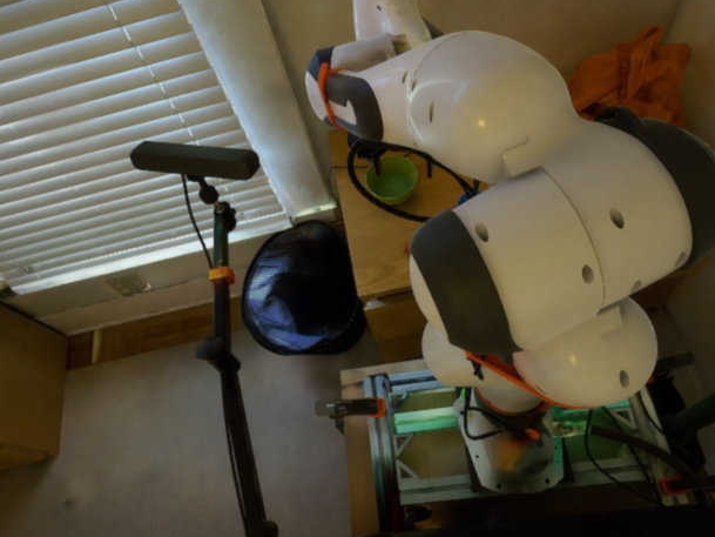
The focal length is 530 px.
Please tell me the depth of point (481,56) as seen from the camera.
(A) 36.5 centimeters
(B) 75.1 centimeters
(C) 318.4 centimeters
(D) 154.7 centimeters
(A)
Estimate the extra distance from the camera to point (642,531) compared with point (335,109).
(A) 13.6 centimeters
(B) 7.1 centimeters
(A)
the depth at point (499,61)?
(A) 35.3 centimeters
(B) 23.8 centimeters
(A)
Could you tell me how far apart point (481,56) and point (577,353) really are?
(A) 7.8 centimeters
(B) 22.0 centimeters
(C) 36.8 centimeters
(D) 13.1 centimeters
(B)
